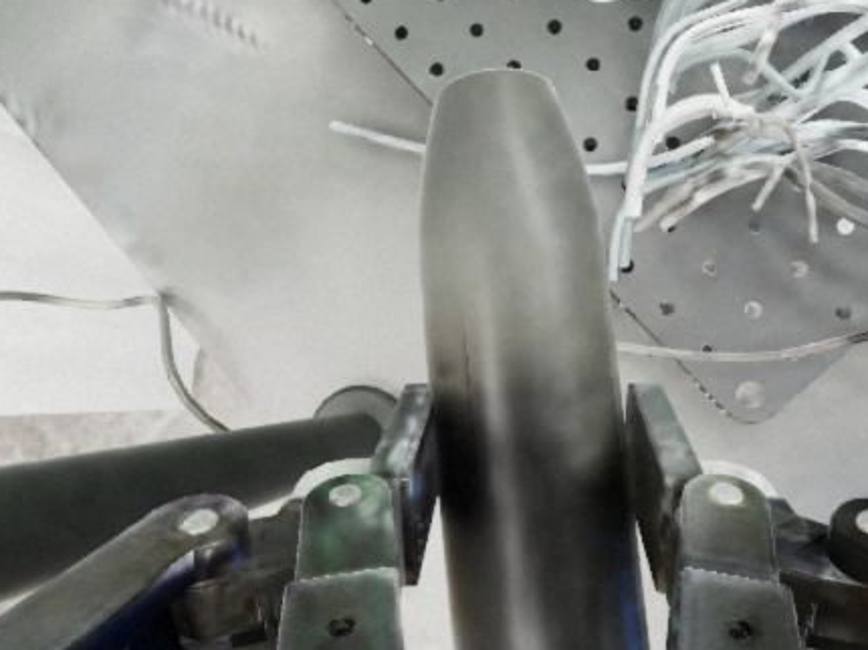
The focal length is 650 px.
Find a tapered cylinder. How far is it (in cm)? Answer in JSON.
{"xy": [487, 186], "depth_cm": 11.8}
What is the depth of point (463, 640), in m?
0.12
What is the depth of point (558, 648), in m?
0.11
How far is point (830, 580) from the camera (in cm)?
8.4
